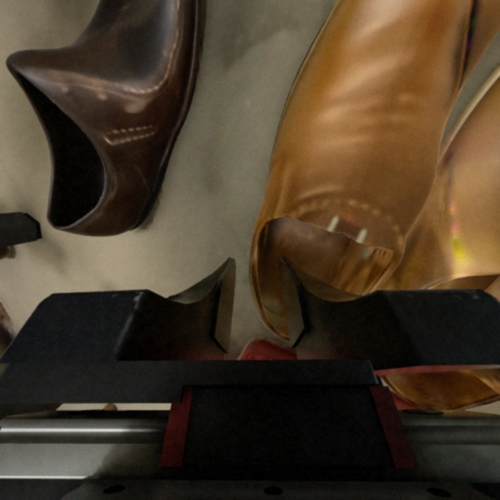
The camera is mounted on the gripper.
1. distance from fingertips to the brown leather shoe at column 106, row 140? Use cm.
Approximately 15.2 cm
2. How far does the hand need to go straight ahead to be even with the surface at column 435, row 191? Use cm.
Approximately 1.6 cm
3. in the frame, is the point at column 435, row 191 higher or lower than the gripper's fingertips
Higher
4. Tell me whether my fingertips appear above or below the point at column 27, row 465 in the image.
Above
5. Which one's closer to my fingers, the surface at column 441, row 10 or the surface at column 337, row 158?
The surface at column 337, row 158
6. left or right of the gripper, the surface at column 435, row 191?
Right
